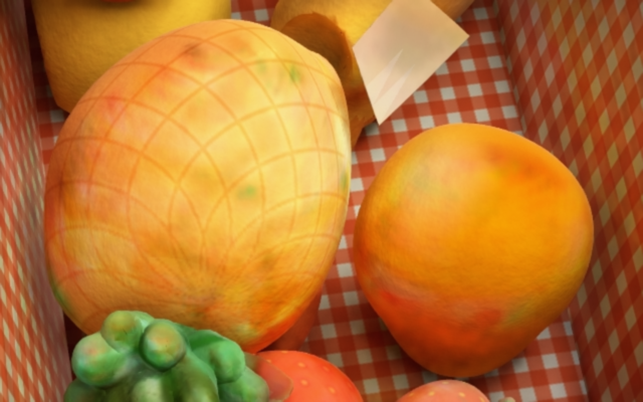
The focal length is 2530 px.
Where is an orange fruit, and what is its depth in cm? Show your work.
Position in the image: (465, 278)
Edges: (386, 325), (554, 156)
Apparent size = √((554 - 386)² + (325 - 156)²) = 238 px
Actual size ≈ 5.8 cm
Distance = focal length · actual size / apparent size = 2530 · 5.8 / 238 = 61.7 cm
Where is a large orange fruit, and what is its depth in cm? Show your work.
Position in the image: (174, 220)
Edges: (44, 210), (347, 210)
Apparent size = 347 - 44 = 303 px
Actual size ≈ 7.3 cm
Distance = focal length · actual size / apparent size = 2530 · 7.3 / 303 = 61.0 cm
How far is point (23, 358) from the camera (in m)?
0.585
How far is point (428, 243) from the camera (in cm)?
59.6
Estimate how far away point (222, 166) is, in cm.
58.5
